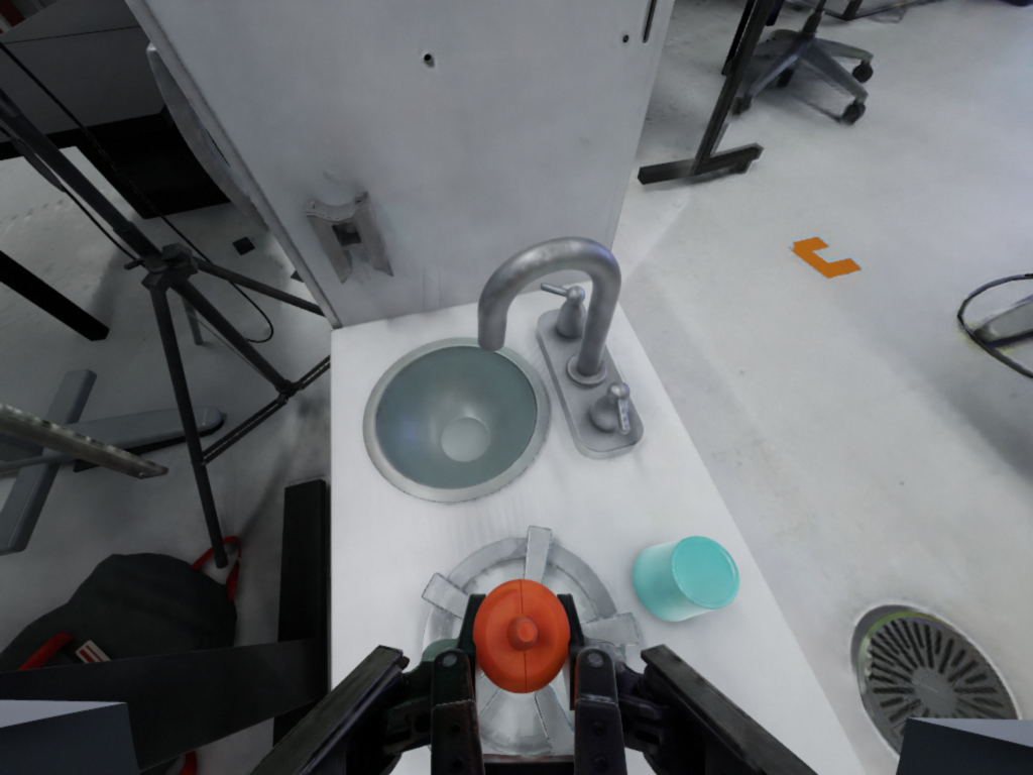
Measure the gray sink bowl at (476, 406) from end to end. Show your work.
True span ~ 16.3 cm
Edges: (363, 419), (548, 419)
Span in the image = 548 - 363 = 185 px
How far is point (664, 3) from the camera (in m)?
0.24
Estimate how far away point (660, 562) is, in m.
0.24
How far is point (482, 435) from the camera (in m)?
0.40
